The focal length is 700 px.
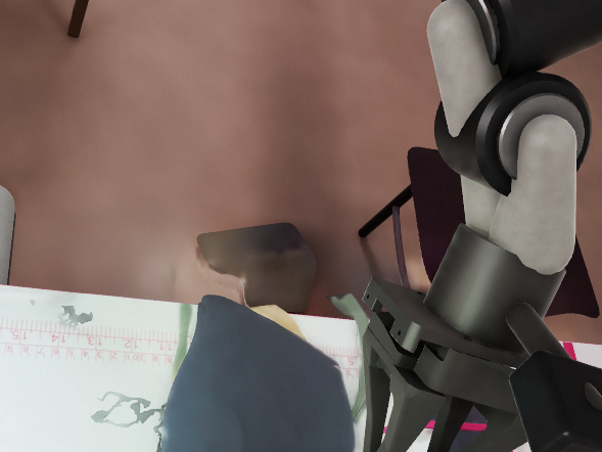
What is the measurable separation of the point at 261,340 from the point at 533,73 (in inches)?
12.04

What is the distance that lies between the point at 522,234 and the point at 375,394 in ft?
0.395

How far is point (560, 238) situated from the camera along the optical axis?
1.070 feet

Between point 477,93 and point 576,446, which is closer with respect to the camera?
point 576,446

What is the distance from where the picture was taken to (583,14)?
0.987 ft

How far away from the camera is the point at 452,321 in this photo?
0.346 m

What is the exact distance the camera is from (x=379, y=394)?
384mm

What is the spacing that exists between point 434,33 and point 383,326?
0.151 metres

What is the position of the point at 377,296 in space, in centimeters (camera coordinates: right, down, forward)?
(3.9, 3.6, 36.5)

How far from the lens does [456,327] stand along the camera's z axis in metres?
0.345

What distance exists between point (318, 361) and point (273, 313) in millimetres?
52

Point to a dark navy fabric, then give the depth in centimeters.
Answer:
(247, 408), 50.9 centimeters

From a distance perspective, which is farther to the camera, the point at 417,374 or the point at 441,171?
the point at 441,171

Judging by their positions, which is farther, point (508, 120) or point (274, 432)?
point (274, 432)

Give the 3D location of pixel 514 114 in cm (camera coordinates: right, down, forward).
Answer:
(9.3, -4.9, 30.8)

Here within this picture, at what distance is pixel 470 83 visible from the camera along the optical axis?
12.44 inches

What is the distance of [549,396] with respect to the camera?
27.5 centimetres

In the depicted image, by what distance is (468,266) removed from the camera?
1.130ft
